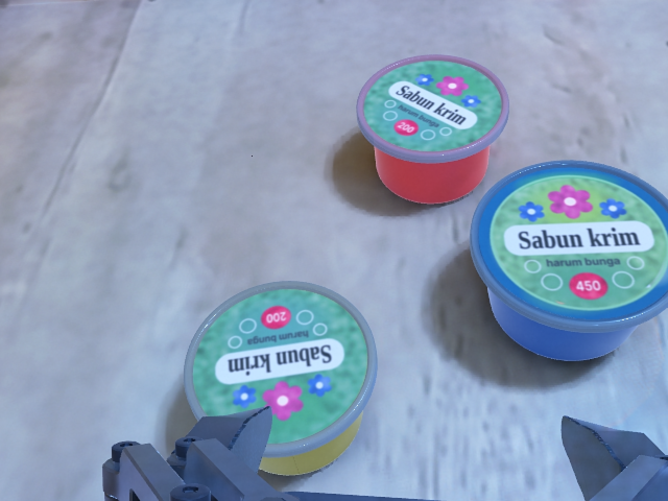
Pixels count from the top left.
What is the depth value of point [362, 358] (m)? Round it. Reply in plain English.
Answer: Point [362, 358] has a depth from the camera of 0.38 m.
What is the depth value of point [491, 493] (m)? Round it. Reply in plain English.
Answer: Point [491, 493] has a depth from the camera of 0.38 m.
What is the depth value of point [523, 198] (m)? Round it. Reply in plain English.
Answer: Point [523, 198] has a depth from the camera of 0.42 m.
What is the depth value of point [564, 427] (m)? Round it. Reply in plain English.
Answer: Point [564, 427] has a depth from the camera of 0.22 m.
What is the depth value of point [648, 392] (m)? Round it. Reply in plain English.
Answer: Point [648, 392] has a depth from the camera of 0.41 m.
What is the depth value of point [112, 194] (m)? Round it. Reply in plain English.
Answer: Point [112, 194] has a depth from the camera of 0.54 m.
Roughly how far is point [362, 358] from point [199, 486] in the actual scene (m)? Round it. Reply in plain English.
Answer: The direct distance between point [362, 358] and point [199, 486] works out to 0.26 m.
